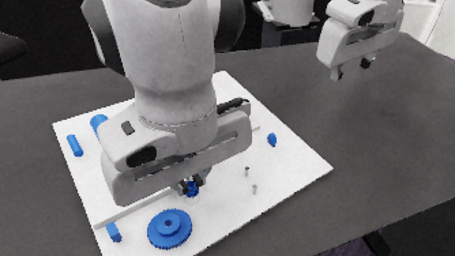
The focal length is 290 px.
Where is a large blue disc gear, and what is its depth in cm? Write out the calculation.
Pixel: (162, 230)
Endpoints: (147, 229), (192, 229)
Span in pixels = 192 − 147 = 45 px
Real span ≈ 6.3 cm
Depth = focal length × real span / span in pixels = 290 × 6.3 / 45 = 40.6 cm
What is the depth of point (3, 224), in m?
0.421
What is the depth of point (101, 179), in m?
0.464
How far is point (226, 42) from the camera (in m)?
0.369
